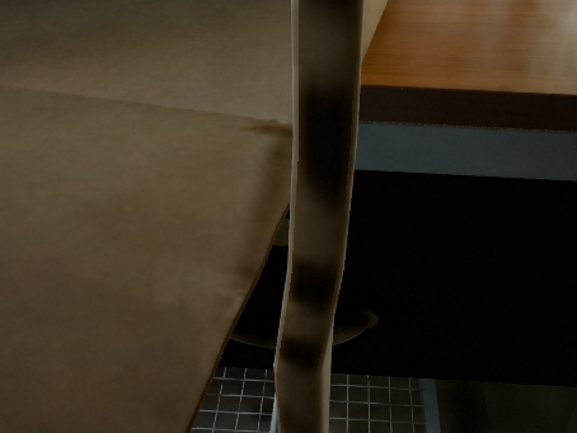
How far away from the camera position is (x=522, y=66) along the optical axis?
0.296m

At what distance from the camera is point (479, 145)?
29.6 cm

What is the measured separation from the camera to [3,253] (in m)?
0.183

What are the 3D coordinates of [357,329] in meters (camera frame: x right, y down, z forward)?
(0.036, 0.059, 0.353)

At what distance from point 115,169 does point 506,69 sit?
0.579ft

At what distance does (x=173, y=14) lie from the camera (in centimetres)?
32.9

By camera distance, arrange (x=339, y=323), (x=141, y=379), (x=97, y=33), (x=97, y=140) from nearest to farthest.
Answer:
(x=141, y=379) → (x=97, y=140) → (x=97, y=33) → (x=339, y=323)

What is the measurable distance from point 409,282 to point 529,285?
6.1 cm

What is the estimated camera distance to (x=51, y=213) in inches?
7.79

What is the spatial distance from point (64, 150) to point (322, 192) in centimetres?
21.0

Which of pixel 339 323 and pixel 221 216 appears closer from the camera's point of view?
pixel 221 216

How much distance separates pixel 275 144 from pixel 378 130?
0.256 feet

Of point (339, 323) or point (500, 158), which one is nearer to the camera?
point (500, 158)

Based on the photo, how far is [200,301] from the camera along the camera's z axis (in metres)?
0.169

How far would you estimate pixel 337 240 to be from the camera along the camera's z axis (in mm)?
34

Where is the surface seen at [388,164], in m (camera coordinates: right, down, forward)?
(0.046, -0.024, 0.306)

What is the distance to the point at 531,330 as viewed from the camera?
1.190 ft
